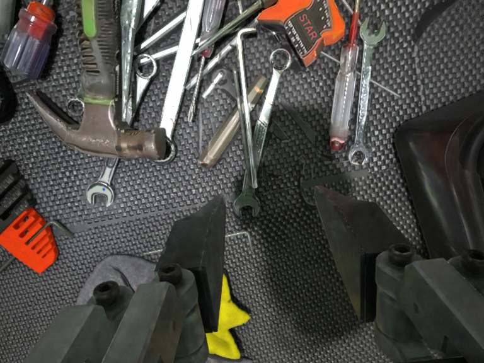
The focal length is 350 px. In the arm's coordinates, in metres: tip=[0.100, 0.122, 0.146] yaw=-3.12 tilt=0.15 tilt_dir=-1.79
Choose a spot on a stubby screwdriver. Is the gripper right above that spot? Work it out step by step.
Stubby screwdriver: at (36, 31)
Going straight down, the gripper lands at: (253, 149)
Gap right in the image ~ -0.147 m
Gap up in the image ~ 0.105 m
Image right, in the arm's axes = (cos(yaw), sin(yaw)) = (cos(-3.12), sin(-3.12)) = (-1.000, -0.022)
Image up, in the arm's axes = (-sin(yaw), cos(yaw)) = (0.022, -1.000)
Move = gap right * image right + gap up * image up = -0.147 * (-1.000, -0.022) + 0.105 * (0.022, -1.000) = (0.149, -0.102) m
Target = tip + move = (0.100, 0.122) + (0.149, -0.102) = (0.249, 0.020) m
Length of the move = sqrt(0.149**2 + (-0.102)**2) = 0.181 m
Lined up (within 0.02 m)? 0.181 >= 0.02, so no
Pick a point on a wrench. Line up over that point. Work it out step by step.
Wrench: at (145, 79)
Going straight down, the gripper lands at: (253, 149)
Gap right in the image ~ -0.079 m
Gap up in the image ~ 0.066 m
Image right, in the arm's axes = (cos(yaw), sin(yaw)) = (cos(-3.12), sin(-3.12)) = (-1.000, -0.022)
Image up, in the arm's axes = (-sin(yaw), cos(yaw)) = (0.022, -1.000)
Move = gap right * image right + gap up * image up = -0.079 * (-1.000, -0.022) + 0.066 * (0.022, -1.000) = (0.080, -0.064) m
Target = tip + move = (0.100, 0.122) + (0.080, -0.064) = (0.180, 0.058) m
Length of the move = sqrt(0.080**2 + (-0.064)**2) = 0.102 m
Lined up before the move (within 0.02 m)? 0.102 >= 0.02, so no
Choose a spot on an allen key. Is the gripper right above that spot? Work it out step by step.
Allen key: at (46, 224)
Going straight down, the gripper lands at: (253, 149)
Gap right in the image ~ -0.183 m
Gap up in the image ~ -0.043 m
Image right, in the arm's axes = (cos(yaw), sin(yaw)) = (cos(-3.12), sin(-3.12)) = (-1.000, -0.022)
Image up, in the arm's axes = (-sin(yaw), cos(yaw)) = (0.022, -1.000)
Move = gap right * image right + gap up * image up = -0.183 * (-1.000, -0.022) + (-0.043) * (0.022, -1.000) = (0.182, 0.047) m
Target = tip + move = (0.100, 0.122) + (0.182, 0.047) = (0.282, 0.169) m
Length of the move = sqrt(0.182**2 + 0.047**2) = 0.188 m
Lined up (within 0.02 m)? 0.188 >= 0.02, so no
